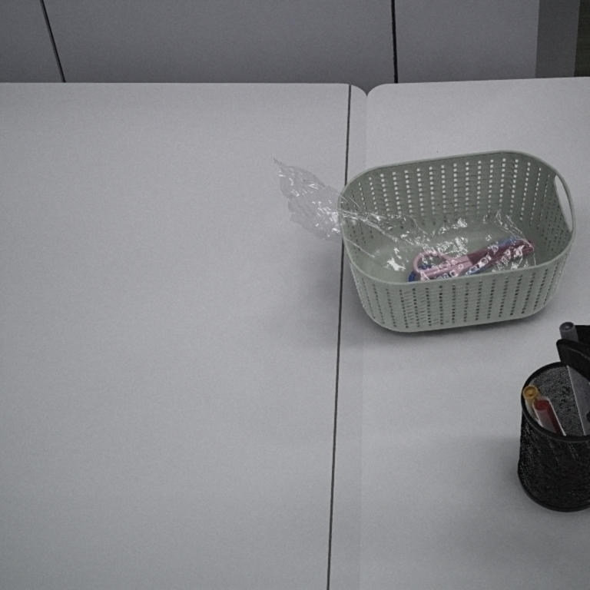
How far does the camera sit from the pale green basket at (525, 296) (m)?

1.26

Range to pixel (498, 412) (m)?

1.24

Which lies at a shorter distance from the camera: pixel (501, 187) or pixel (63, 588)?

pixel (63, 588)

